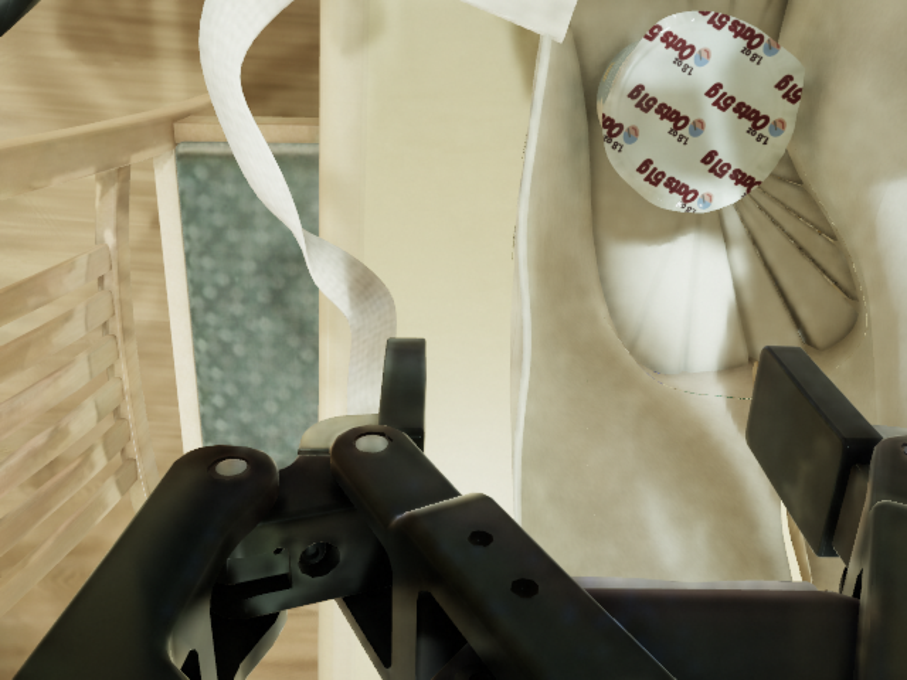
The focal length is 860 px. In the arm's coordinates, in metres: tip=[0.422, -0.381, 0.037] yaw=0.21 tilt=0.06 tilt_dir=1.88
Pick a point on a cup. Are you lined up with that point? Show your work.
Cup: pixel (734, 123)
Where the gripper would land: (523, 223)
Gap right in the image ≈ 0.120 m
Gap up in the image ≈ 0.020 m
Image right, in the arm's axes = (cos(yaw), sin(yaw)) = (cos(0.21), sin(0.21)) = (0.978, 0.208)
Image up, in the arm's axes = (-sin(yaw), cos(yaw)) = (-0.208, 0.978)
Move = gap right × image right + gap up × image up = 0.120 × (0.978, 0.208) + 0.020 × (-0.208, 0.978) = (0.113, 0.045) m
Target = tip + move = (0.422, -0.381) + (0.113, 0.045) = (0.535, -0.336) m
Distance to move = √(0.113² + 0.045²) = 0.122 m
Lined up (within 0.02 m)? 0.122 ≥ 0.02, so no
